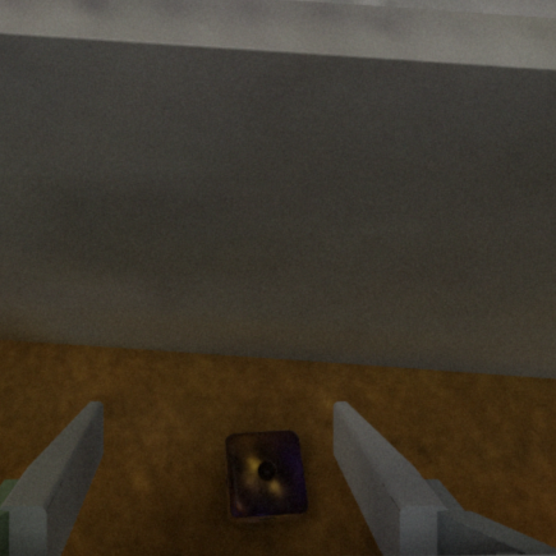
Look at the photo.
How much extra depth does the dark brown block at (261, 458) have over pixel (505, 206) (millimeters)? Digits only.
96
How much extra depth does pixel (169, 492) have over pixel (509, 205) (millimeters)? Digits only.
119
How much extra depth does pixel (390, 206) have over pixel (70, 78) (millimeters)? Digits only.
58
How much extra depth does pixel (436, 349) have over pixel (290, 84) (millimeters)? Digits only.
187
